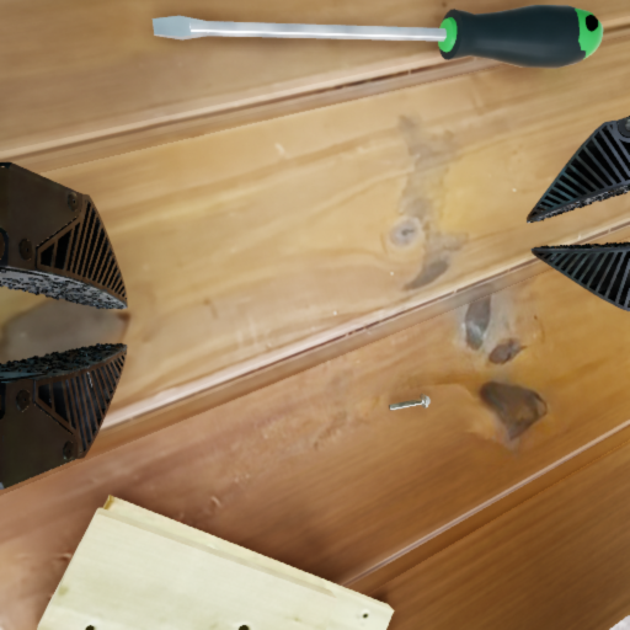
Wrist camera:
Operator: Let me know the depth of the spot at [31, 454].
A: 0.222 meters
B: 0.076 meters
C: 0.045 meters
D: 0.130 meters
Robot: D
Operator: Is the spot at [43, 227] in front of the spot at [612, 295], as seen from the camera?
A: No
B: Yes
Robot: B
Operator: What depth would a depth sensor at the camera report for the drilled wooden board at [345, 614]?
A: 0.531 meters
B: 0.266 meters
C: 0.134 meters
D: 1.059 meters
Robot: B
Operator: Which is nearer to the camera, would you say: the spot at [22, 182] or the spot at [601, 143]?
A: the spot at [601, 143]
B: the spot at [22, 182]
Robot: B
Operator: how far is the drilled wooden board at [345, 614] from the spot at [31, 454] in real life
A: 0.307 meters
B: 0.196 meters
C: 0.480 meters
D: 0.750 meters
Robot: B
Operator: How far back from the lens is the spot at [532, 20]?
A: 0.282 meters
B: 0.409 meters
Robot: A
